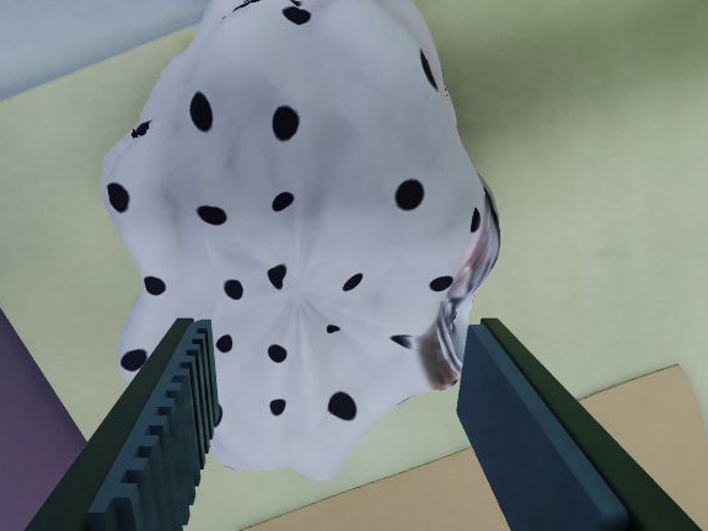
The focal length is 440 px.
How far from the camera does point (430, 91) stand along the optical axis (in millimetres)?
171

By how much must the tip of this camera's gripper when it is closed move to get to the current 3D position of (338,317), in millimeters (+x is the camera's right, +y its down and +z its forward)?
(-3, 0, 98)

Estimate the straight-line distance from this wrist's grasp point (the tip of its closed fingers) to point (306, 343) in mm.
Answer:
105

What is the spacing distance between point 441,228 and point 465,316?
0.187 ft

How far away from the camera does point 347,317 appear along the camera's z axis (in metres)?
0.193

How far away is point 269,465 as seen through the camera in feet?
0.707

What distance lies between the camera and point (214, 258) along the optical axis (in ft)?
0.604

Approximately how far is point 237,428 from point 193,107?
14.7 centimetres

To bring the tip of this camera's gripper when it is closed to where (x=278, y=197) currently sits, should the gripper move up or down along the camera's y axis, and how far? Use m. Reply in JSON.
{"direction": "up", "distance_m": 0.050}

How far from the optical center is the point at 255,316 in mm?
189

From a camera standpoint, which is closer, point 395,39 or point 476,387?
point 476,387

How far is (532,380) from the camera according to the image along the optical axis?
0.246 feet

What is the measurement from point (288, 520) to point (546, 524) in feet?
1.052

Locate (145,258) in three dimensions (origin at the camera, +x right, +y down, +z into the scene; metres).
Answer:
(-0.088, -0.003, 0.181)

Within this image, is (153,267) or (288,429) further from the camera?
(288,429)

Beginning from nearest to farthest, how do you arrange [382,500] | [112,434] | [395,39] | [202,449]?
[112,434], [202,449], [395,39], [382,500]

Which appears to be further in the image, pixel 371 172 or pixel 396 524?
pixel 396 524

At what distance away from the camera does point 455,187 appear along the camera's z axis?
182 mm

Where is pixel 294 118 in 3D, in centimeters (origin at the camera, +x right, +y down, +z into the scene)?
(-2.2, -5.3, 15.9)

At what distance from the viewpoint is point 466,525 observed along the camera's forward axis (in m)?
0.346

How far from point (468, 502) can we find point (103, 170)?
12.89 inches

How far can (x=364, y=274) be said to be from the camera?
18.7 centimetres

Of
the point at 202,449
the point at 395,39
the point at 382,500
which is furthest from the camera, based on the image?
the point at 382,500

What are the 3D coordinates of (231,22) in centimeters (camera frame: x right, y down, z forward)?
(-4.2, -8.4, 15.0)

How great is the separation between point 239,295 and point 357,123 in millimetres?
84

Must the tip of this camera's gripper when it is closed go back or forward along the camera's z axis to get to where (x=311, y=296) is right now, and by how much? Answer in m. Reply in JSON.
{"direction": "forward", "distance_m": 0.091}

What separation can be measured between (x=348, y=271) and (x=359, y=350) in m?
0.044
